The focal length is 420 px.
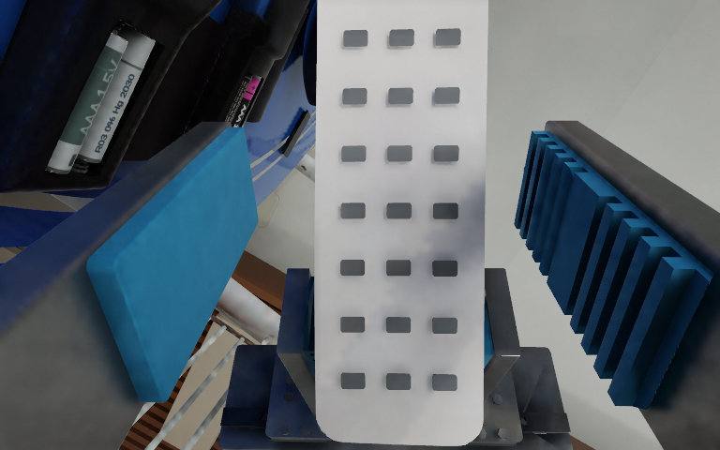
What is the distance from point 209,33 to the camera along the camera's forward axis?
179 mm

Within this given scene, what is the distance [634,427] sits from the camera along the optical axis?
1.060m

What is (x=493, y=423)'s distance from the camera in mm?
162

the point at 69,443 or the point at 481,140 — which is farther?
the point at 481,140

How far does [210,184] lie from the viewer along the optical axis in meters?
0.065

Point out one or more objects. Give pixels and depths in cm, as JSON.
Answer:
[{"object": "small black battery cover", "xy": [293, 135], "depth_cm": 38.9}, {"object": "white remote", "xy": [433, 274], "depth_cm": 9.2}]

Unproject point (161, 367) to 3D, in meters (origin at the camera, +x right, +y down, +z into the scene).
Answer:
(-0.024, 0.017, 0.051)

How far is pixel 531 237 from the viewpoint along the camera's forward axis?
0.079 meters

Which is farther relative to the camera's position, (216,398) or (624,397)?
(216,398)

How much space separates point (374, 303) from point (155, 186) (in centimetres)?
5.4

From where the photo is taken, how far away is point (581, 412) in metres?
1.071

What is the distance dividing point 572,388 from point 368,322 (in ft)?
3.821

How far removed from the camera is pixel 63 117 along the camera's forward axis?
0.115 metres

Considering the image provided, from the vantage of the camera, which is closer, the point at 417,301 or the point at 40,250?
the point at 40,250

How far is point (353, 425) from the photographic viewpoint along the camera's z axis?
0.312ft

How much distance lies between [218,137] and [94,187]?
94 mm

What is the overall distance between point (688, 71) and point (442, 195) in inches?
40.83

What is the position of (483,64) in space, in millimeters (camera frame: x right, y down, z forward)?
(27, -35, 91)
